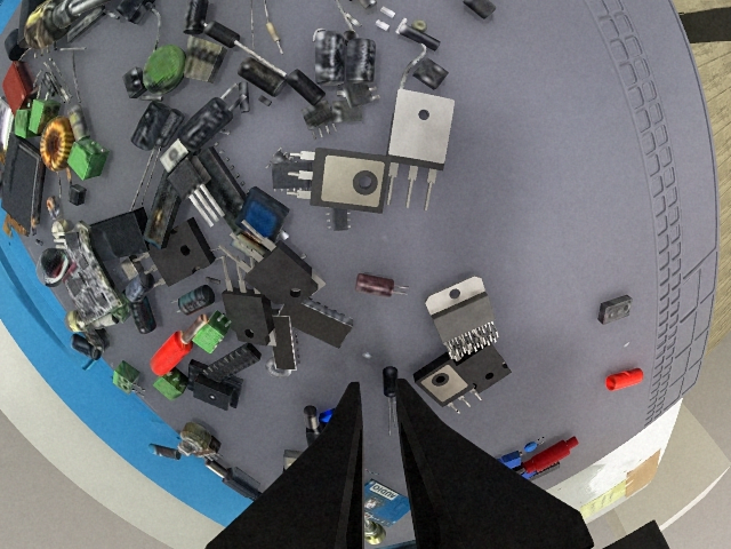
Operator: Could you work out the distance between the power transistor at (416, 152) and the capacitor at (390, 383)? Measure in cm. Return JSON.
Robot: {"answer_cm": 7.8}
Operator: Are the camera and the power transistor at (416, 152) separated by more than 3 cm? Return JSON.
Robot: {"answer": true}
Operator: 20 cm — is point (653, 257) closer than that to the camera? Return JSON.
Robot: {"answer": true}
